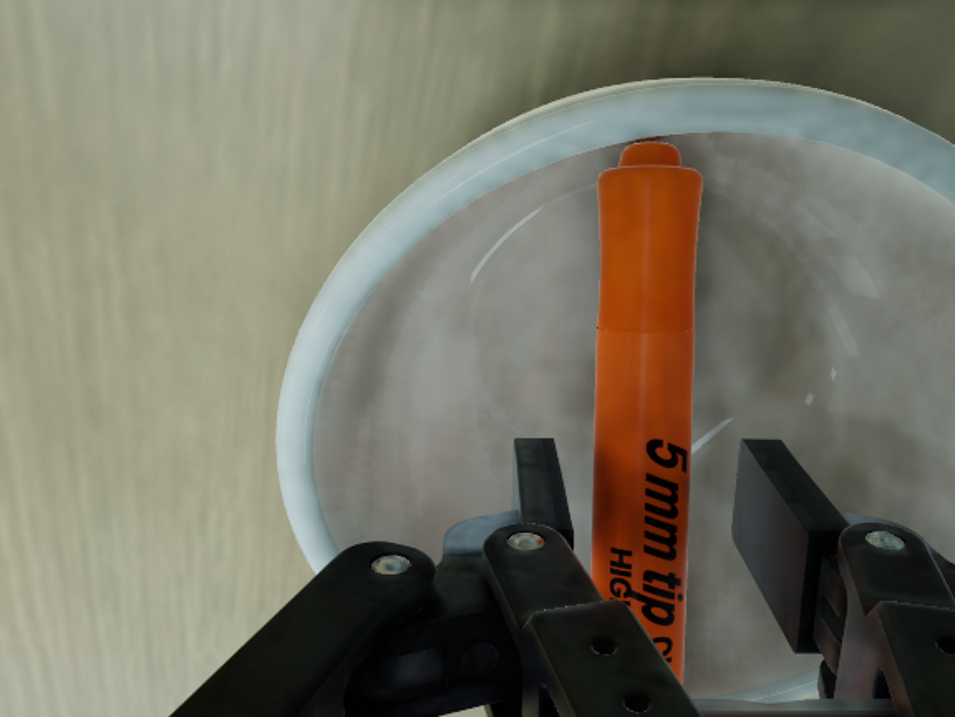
> Is the surface at column 458, row 453 on the gripper's line, within 4.8 cm? Answer yes or no.
yes
> Give me the in-plane correction for aiming the gripper at the surface at column 87, row 146. Give it in cm.
11.0 cm left / 6.1 cm up
> If I'm looking through this camera, how far away is the surface at column 458, row 453 in cm?
19.8 cm
